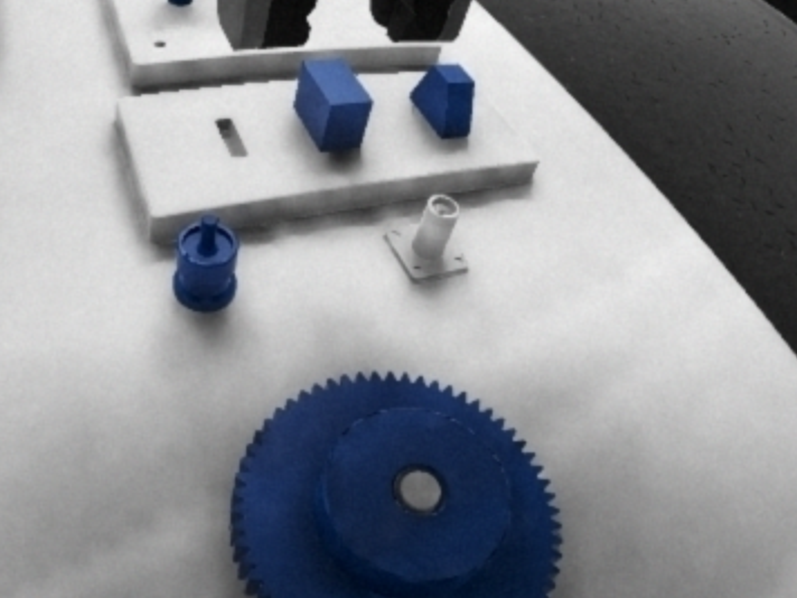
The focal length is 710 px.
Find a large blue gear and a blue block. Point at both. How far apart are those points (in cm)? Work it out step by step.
Large blue gear: pixel (341, 444), depth ≈ 11.8 cm
Blue block: pixel (453, 110), depth ≈ 20.0 cm
Gap in the image plane ≈ 8.1 cm
Depth gap = 20.0 - 11.8 = 8.2 cm
Distance = √(gap in the image plane² + depth gap²) = √(8.1² + 8.2²) = 11.5 cm
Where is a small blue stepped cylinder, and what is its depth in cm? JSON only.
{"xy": [191, 281], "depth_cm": 14.5}
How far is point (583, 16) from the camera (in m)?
0.34
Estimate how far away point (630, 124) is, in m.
0.27
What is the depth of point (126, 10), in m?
0.21
